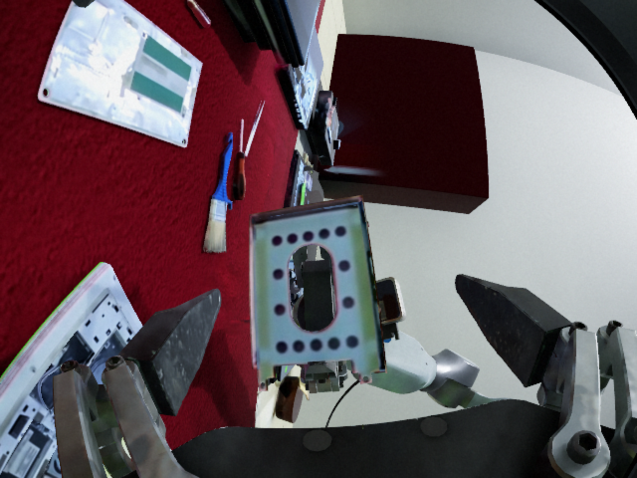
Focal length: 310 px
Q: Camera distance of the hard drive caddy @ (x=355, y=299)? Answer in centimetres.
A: 16.7 centimetres
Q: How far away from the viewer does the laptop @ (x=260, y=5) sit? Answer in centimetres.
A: 33.9 centimetres
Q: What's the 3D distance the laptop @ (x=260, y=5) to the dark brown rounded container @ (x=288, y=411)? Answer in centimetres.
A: 109.3 centimetres
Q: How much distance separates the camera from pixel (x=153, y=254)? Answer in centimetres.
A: 32.2 centimetres
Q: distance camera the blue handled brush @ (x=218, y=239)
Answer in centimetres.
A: 45.3 centimetres
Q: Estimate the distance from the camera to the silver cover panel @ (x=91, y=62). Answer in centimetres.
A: 18.0 centimetres
